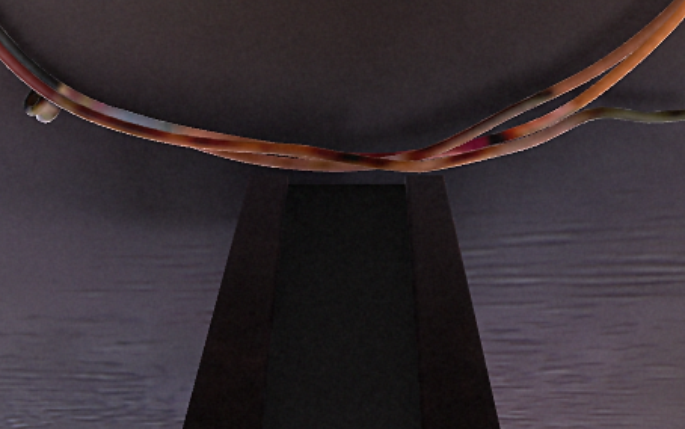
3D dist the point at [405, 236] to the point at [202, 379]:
2.6cm.
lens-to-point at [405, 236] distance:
8.4cm.
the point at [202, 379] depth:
7.0cm.
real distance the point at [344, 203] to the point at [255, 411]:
2.8cm.
